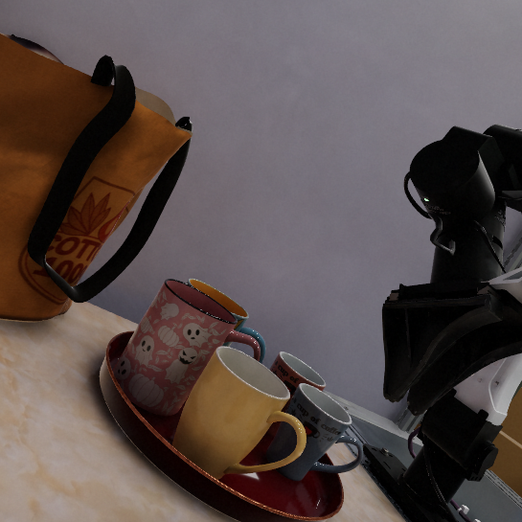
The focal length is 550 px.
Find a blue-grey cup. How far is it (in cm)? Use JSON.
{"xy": [306, 405], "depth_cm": 59.2}
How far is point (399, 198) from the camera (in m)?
0.989
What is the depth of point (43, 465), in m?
0.403
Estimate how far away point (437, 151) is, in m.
0.469
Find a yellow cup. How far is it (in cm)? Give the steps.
Pixel: (208, 422)
Opposite edges: (190, 392), (298, 456)
Apparent span = √((298 - 190)² + (456 - 392)²) = 126 px
Real span ≈ 11.1 cm
Distance from the camera = focal length × real span / apparent span = 550 × 11.1 / 126 = 48.5 cm
